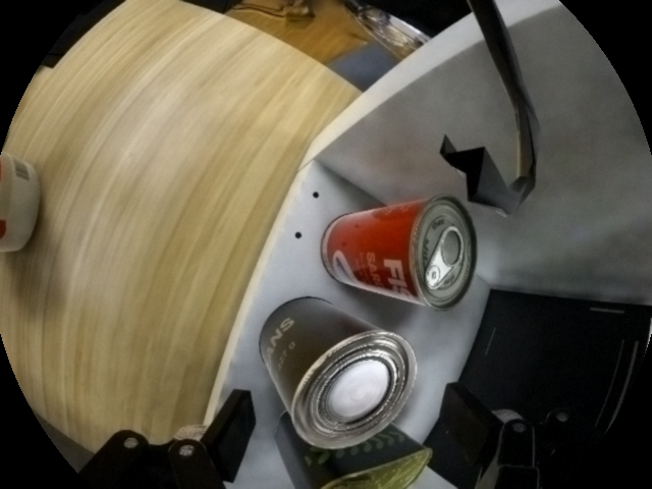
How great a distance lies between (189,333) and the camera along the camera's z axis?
158 mm

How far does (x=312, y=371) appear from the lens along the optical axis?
7.9 cm

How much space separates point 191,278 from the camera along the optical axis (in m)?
0.160

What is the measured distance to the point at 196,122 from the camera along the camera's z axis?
15.8 cm

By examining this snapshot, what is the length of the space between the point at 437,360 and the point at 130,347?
1.021 feet

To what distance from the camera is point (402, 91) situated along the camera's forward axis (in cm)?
7.7

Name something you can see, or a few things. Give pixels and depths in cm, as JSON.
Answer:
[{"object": "silver topped can", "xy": [302, 343], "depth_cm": 9.9}]

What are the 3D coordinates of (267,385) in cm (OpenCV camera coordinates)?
(-4.3, 10.3, 14.5)

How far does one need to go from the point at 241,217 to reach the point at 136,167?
0.342 ft

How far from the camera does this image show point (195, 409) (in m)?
0.153

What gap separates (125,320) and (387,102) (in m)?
0.232

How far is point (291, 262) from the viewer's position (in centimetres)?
15.5

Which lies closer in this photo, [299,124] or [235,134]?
[235,134]

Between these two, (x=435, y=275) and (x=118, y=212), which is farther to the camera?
(x=118, y=212)

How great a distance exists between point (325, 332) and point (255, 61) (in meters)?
0.247

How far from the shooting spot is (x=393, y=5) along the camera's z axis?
8.33 inches

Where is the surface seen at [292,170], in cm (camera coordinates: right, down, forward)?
(-2.9, -6.5, 19.6)

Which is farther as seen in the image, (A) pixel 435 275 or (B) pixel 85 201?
(B) pixel 85 201
